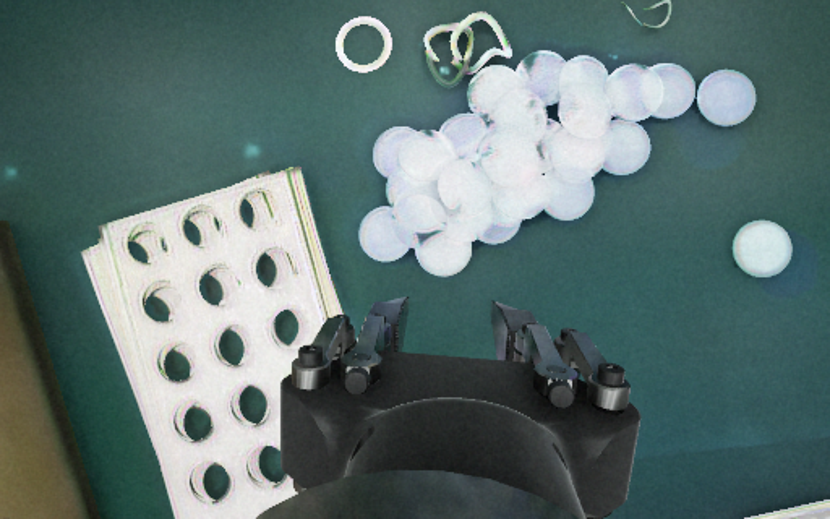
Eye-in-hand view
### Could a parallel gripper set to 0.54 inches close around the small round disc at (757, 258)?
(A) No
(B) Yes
(A)

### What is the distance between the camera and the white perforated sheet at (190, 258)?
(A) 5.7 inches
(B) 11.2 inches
(B)

